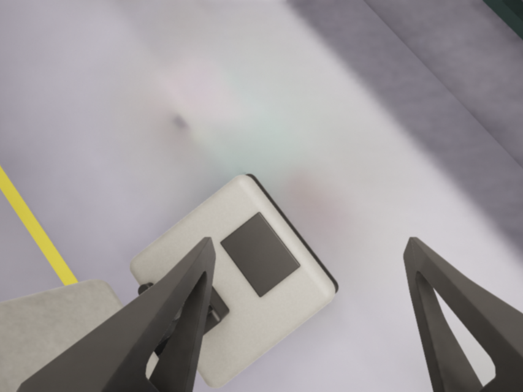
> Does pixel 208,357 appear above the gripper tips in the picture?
No.
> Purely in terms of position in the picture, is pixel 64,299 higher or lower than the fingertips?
Pixel 64,299 is lower in the picture.
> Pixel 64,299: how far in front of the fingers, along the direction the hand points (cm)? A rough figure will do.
About 6 centimeters.
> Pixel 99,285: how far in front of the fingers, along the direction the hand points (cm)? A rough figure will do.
About 10 centimeters.
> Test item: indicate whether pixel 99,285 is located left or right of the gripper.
Left, I think.
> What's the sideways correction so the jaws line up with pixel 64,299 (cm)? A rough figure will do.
My estimate is 23 centimeters to the left.
